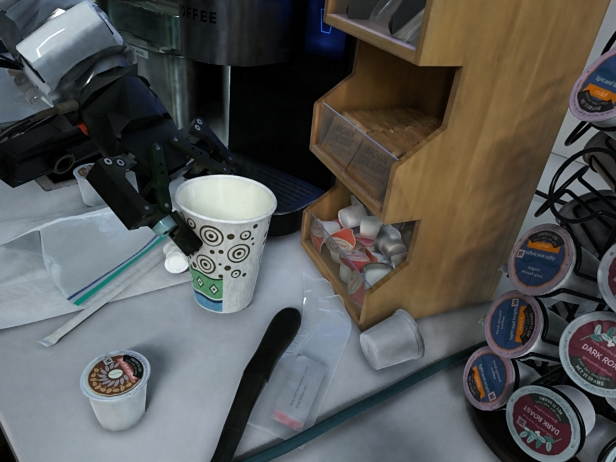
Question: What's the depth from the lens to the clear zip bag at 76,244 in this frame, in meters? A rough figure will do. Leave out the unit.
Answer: 0.50

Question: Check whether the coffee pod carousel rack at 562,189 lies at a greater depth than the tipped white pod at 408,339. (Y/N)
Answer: N.

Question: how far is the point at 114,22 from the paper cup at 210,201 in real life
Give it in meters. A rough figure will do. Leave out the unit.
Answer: 0.48

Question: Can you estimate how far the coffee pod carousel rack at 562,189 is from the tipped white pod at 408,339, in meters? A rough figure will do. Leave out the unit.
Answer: 0.19

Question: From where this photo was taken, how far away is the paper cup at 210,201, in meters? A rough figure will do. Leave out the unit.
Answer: 0.47

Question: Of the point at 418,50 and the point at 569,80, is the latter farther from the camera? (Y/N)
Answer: Y.

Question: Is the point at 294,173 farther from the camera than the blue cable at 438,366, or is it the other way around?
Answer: point at 294,173

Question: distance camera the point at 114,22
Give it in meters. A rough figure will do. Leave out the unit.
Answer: 0.77

